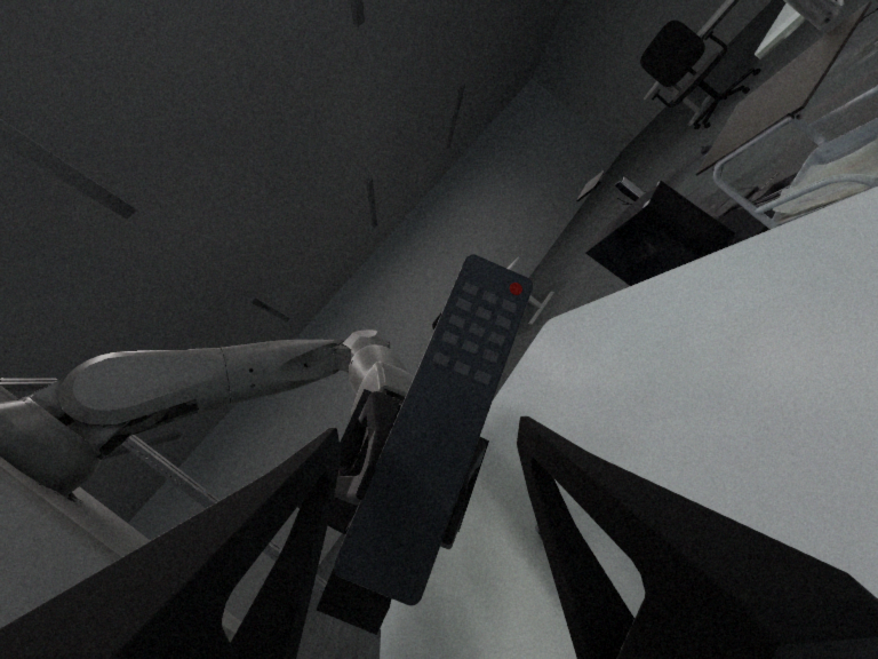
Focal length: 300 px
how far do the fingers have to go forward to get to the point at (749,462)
Still 6.0 cm.
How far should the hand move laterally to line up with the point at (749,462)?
Maybe 22.8 cm right.
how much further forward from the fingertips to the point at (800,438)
Around 5.4 cm to go.
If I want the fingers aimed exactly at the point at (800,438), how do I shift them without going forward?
Adjust 24.6 cm right and 6.3 cm down.
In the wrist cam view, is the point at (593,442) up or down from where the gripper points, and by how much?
You need 18.4 cm down.
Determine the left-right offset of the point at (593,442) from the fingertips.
20.0 cm right.
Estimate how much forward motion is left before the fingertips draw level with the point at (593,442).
Looks like 18.2 cm.
